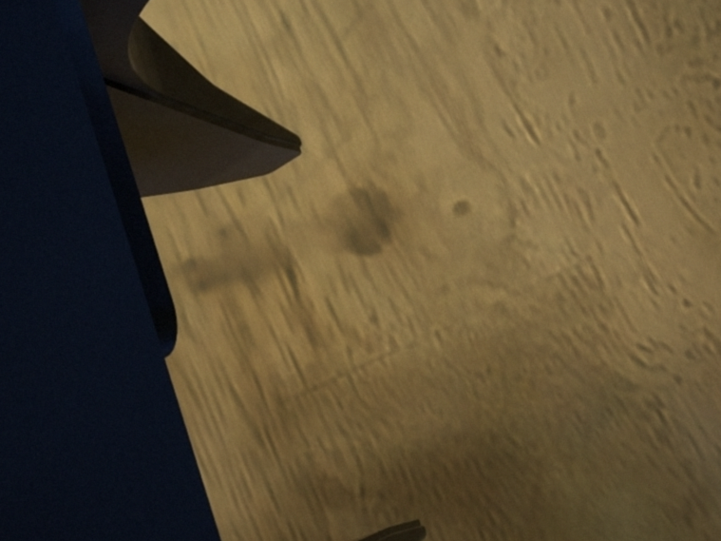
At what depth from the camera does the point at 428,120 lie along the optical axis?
0.482m

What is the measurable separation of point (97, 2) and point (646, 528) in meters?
0.219

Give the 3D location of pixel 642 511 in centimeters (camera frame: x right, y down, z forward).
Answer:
(5.2, 4.4, 46.8)

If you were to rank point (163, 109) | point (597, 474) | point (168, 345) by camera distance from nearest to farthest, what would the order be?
point (168, 345), point (163, 109), point (597, 474)

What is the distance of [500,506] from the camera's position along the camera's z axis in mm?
471

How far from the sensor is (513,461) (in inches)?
18.58

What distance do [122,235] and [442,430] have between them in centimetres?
26.6

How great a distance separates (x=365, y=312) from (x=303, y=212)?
0.074 ft

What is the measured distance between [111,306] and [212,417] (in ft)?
0.891

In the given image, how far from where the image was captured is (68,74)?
0.214m

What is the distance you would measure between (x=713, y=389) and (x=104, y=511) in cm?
27.7

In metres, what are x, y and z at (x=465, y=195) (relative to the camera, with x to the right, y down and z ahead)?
(0.020, -0.014, 0.479)

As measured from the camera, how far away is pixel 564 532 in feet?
1.539

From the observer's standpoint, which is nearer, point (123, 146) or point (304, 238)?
point (123, 146)

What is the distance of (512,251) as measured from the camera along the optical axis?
477mm

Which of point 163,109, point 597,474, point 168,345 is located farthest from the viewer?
point 597,474

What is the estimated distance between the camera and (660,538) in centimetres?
46.7

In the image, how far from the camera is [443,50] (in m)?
0.483

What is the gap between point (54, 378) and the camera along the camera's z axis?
20.6cm

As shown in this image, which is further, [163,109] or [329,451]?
[329,451]

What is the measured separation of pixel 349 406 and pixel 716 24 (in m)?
0.099

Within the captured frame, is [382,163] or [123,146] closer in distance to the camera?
[123,146]

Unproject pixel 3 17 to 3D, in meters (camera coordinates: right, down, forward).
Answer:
(-0.030, -0.021, 0.212)
